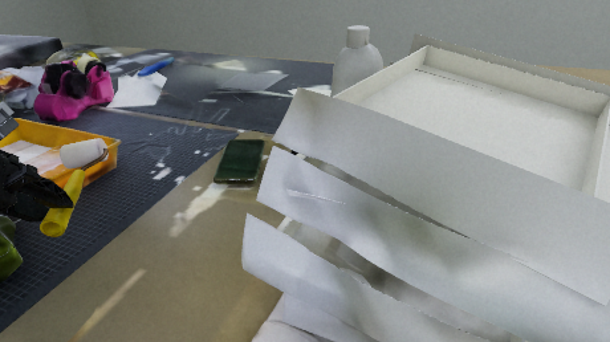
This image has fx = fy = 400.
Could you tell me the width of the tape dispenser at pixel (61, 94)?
188 mm, roughly.
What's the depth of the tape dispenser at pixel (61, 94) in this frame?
I'd say 940 mm.
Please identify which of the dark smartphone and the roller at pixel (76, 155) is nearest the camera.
Should be the roller.
